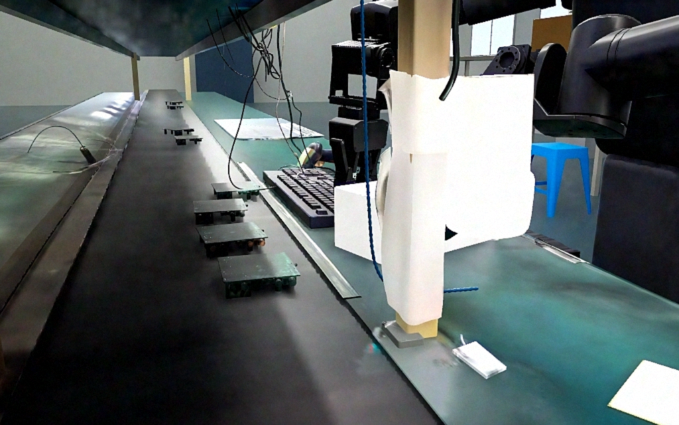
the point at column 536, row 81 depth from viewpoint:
0.660 meters
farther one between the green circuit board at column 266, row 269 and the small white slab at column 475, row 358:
the green circuit board
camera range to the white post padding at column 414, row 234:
0.521 meters
